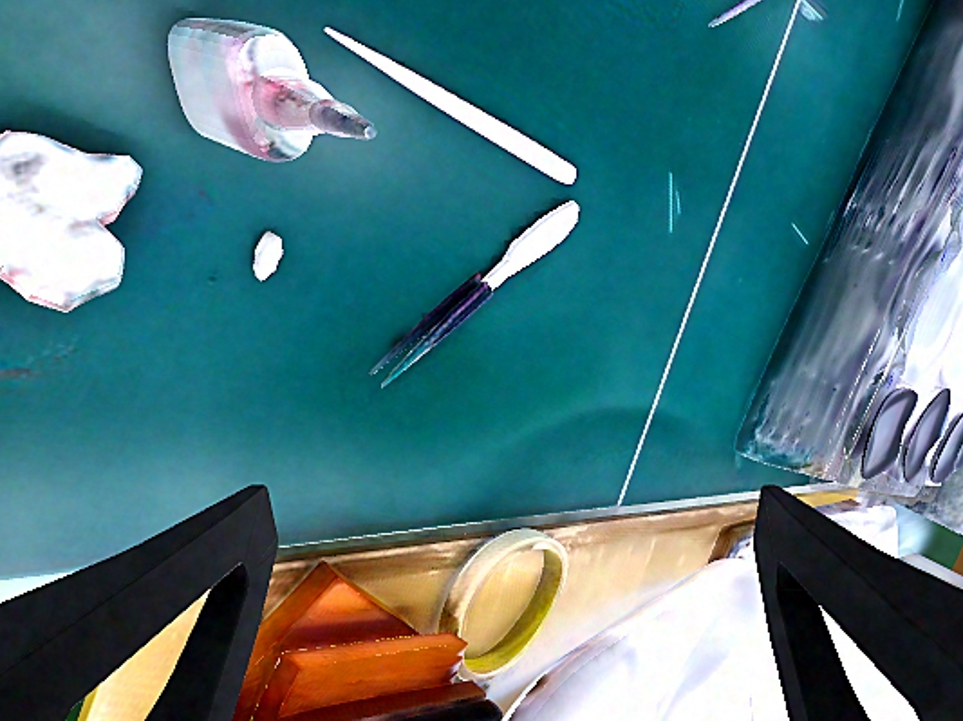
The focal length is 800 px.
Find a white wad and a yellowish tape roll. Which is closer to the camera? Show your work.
White wad: pixel (24, 197), depth ≈ 22.1 cm
Yellowish tape roll: pixel (503, 544), depth ≈ 43.6 cm
Comparison: 22.1 < 43.6
Closer to the camera: white wad
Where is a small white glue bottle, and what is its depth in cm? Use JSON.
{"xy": [264, 87], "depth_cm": 21.4}
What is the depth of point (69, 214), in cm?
22.8
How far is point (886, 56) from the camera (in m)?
0.584
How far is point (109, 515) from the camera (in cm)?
28.9
